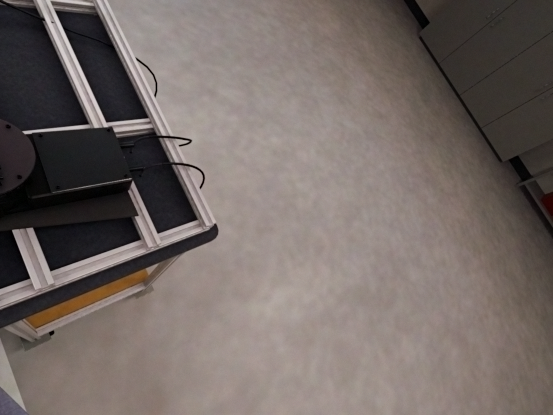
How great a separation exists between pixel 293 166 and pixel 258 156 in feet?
0.74

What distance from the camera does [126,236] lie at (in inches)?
18.75

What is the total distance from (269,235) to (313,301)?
37.3 centimetres

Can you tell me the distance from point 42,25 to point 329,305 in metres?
1.39

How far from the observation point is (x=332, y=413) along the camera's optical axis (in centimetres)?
125.7

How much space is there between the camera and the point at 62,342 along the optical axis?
0.91 metres

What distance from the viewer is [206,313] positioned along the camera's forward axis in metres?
1.15

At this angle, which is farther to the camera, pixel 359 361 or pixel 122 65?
pixel 359 361

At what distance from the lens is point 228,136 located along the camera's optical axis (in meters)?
1.55

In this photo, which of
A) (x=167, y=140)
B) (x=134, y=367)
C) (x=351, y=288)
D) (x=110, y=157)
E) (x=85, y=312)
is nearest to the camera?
(x=110, y=157)

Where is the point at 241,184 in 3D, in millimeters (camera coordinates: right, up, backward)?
(-169, 112, -1476)

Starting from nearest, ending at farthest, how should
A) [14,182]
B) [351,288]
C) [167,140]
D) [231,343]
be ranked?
[14,182] < [167,140] < [231,343] < [351,288]

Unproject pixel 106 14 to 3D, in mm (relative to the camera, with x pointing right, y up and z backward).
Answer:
(-320, 363, -573)

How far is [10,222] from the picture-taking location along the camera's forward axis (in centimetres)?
37.1

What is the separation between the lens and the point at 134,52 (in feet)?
4.76

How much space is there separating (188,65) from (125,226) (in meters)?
1.38

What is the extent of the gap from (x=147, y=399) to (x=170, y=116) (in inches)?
44.44

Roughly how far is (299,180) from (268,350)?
88.2cm

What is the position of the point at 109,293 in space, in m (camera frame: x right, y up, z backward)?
(-0.474, -0.245, -0.868)

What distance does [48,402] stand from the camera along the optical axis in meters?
0.84

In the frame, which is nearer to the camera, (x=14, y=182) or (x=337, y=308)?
(x=14, y=182)

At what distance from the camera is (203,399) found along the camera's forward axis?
1.04 metres

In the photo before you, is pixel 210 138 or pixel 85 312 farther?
pixel 210 138
